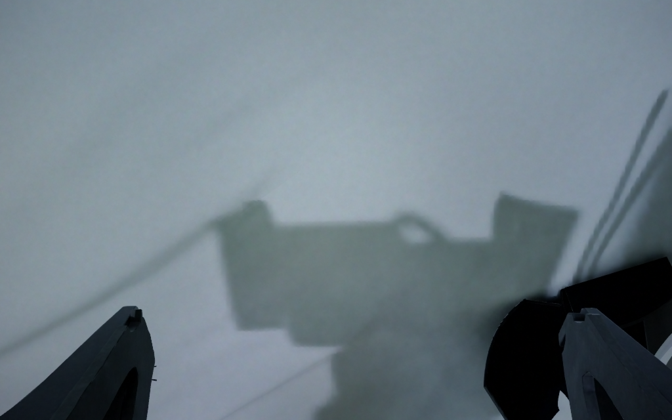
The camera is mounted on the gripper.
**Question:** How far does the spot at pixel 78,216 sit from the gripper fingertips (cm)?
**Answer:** 13.5

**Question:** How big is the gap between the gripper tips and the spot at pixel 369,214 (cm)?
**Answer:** 12.1

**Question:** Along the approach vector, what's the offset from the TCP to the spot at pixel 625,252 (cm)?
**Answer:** 12.6

